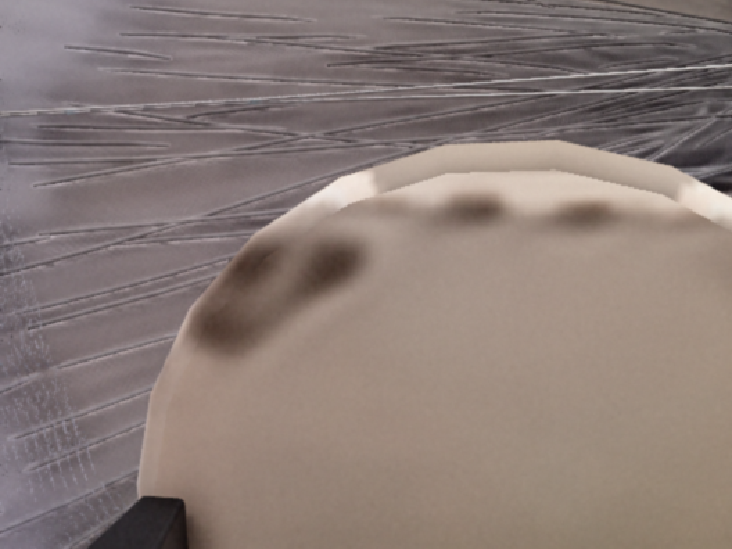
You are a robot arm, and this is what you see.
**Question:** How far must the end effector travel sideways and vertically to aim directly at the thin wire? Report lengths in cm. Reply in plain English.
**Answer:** Move 4.2 cm right and 0.6 cm up.

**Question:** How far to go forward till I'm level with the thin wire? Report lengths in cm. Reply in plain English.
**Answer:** Around 16.8 cm to go.

